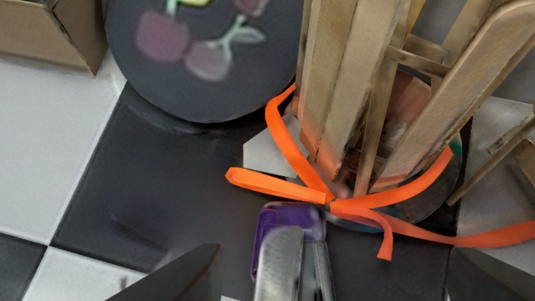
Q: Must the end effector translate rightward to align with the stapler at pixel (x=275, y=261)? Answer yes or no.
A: No.
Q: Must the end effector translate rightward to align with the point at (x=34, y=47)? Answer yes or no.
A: No.
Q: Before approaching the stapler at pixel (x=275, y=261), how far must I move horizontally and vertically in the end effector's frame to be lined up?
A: 15 millimeters left; 22 millimeters down.
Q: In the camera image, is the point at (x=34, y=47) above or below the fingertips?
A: Above.
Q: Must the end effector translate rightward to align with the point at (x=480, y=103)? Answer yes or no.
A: Yes.
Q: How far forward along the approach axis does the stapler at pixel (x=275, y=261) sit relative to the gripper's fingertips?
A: Approx. 44 millimeters.
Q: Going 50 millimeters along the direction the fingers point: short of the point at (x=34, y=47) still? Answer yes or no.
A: Yes.
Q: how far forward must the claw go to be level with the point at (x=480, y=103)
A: Approx. 41 millimeters.
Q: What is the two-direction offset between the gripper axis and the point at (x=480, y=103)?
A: 42 millimeters right; 28 millimeters up.
